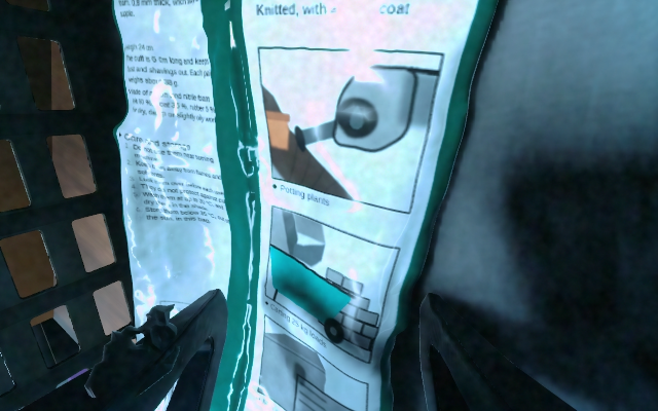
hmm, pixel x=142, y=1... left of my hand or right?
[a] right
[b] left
[b] left

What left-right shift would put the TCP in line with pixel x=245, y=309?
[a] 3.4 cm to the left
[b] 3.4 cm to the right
[a] 3.4 cm to the left

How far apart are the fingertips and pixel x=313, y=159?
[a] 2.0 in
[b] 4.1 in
[a] 2.0 in

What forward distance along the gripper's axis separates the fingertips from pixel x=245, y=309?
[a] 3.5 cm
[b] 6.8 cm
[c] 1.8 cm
[c] 1.8 cm

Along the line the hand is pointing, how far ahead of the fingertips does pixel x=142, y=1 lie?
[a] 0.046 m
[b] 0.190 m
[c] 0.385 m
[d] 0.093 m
[a] 0.046 m

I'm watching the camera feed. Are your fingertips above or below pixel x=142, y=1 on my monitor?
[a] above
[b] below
[b] below

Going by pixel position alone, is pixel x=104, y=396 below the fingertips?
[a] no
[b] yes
[b] yes

